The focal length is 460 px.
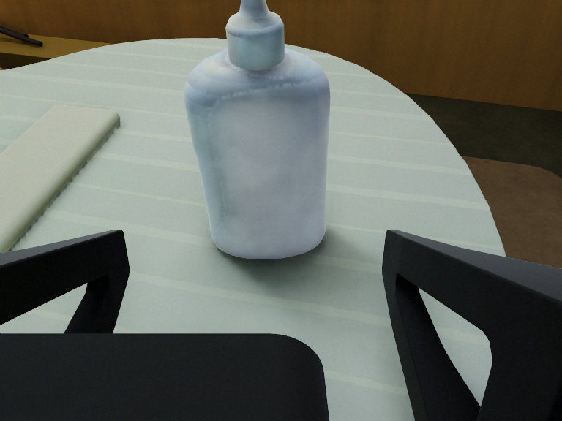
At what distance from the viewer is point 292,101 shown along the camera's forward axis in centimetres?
13.1

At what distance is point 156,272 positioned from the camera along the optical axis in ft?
0.564

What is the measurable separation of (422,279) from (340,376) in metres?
0.058

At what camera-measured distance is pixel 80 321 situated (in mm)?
110

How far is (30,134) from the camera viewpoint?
0.755 ft

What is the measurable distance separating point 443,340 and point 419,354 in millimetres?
50

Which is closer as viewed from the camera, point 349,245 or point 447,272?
point 447,272

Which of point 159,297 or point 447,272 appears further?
point 159,297

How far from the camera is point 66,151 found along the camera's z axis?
0.219 metres

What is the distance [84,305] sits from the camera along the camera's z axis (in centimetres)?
11.3

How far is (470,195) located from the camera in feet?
0.658

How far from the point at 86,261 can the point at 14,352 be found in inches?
2.35

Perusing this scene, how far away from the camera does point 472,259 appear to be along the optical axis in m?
0.080

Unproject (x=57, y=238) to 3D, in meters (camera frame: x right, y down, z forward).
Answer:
(-0.092, 0.012, 0.187)

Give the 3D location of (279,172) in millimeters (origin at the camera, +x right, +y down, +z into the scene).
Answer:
(0, -12, 146)

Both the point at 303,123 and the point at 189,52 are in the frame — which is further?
the point at 189,52

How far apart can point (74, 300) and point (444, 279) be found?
0.132 meters

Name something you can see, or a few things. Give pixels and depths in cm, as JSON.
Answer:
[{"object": "white glue bottle", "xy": [281, 126], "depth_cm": 13.5}]
